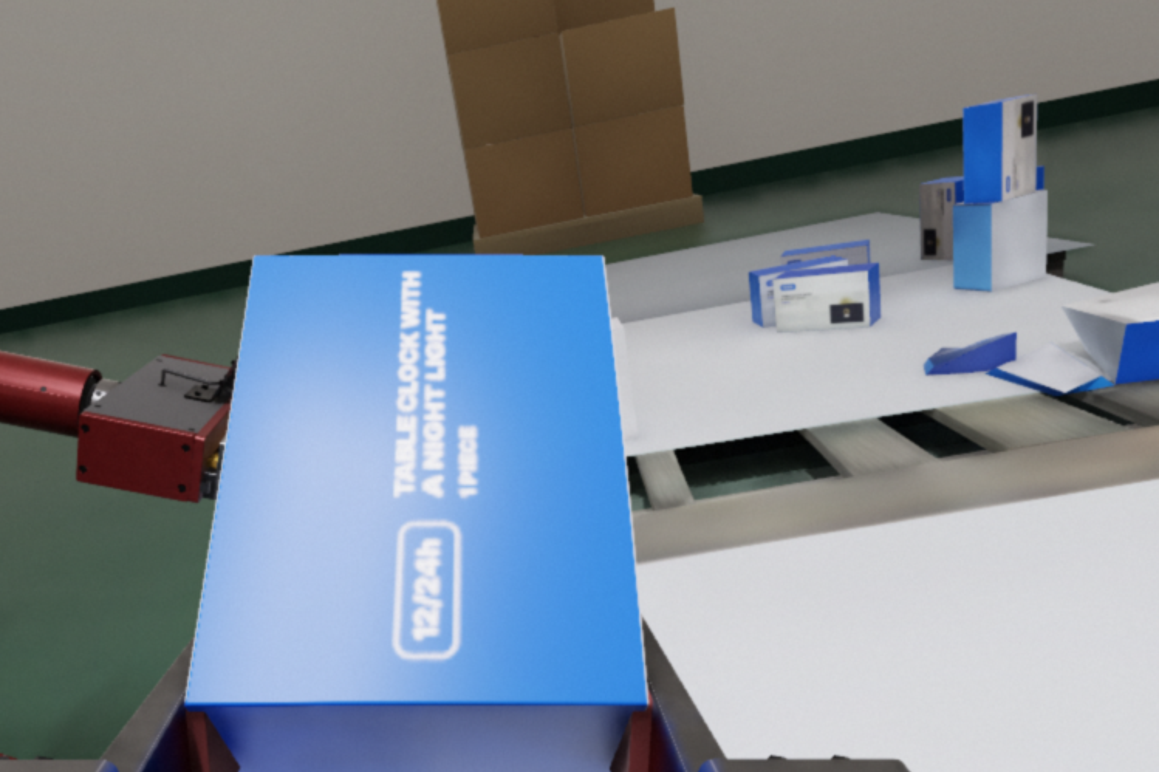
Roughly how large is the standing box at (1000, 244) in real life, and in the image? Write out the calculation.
True size: about 15.0 cm
Edges: (1000, 201), (1000, 288)
Size in pixels = 288 - 201 = 87 px
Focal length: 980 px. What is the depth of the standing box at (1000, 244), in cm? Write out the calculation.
Depth = focal length * true size / size in pixels = 980 * 15.0 / 87 = 169.0 cm
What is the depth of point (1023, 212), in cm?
172.3
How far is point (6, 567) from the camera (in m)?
1.670
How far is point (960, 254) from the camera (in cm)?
179.2
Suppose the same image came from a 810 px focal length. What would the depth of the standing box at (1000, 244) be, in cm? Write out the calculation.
Depth = focal length * true size / size in pixels = 810 * 15.0 / 87 = 139.7 cm
